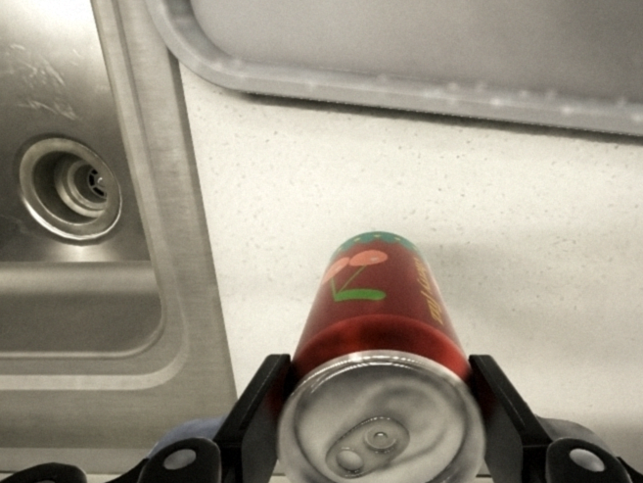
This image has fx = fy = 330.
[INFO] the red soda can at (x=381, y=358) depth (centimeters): 7.6
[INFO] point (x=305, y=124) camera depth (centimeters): 23.2
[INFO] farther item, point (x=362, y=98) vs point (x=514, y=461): point (x=362, y=98)
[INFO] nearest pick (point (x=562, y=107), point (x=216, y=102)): point (x=562, y=107)
